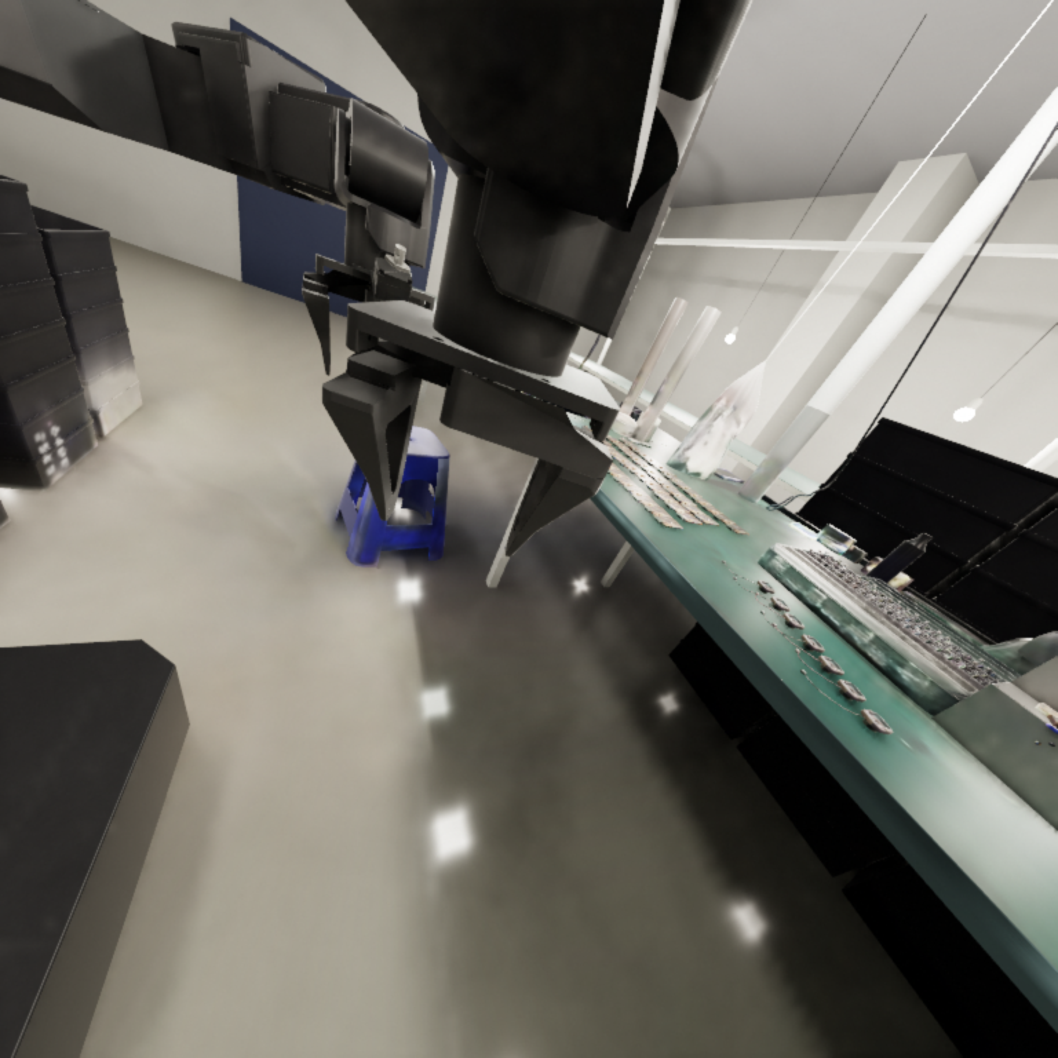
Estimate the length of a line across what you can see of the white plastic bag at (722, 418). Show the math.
Actual span ≈ 12.0 cm
Opposite edges: (708, 407), (740, 431)
Span in the image = √((740 − 708)² + (431 − 407)²) = 40 px
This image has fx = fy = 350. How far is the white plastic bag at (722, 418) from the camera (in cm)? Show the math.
Distance from the camera = focal length × actual span ÷ span in the image = 350 × 12.0 ÷ 40 = 105.0 cm
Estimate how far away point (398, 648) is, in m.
1.091
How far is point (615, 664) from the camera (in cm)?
137.0
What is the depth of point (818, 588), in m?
0.581
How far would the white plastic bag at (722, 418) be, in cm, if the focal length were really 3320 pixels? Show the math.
Distance from the camera = focal length × actual span ÷ span in the image = 3320 × 12.0 ÷ 40 = 996.0 cm
